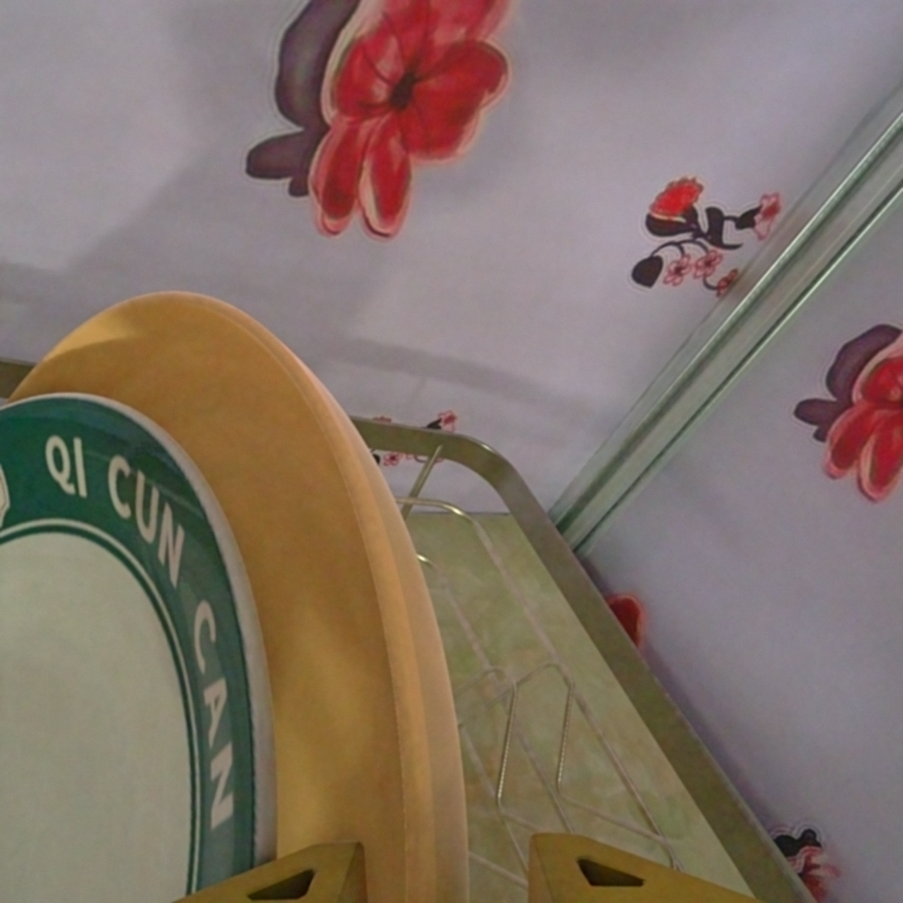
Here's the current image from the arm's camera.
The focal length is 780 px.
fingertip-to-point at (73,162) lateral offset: 117 mm left.
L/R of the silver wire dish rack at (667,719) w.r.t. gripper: Right.
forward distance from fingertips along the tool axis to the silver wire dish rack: 153 mm.
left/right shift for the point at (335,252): 44 mm left.
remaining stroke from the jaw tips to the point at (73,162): 193 mm.
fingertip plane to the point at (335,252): 257 mm.
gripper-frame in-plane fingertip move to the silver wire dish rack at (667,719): 75 mm right, 91 mm down.
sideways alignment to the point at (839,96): 204 mm right.
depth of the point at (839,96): 397 mm.
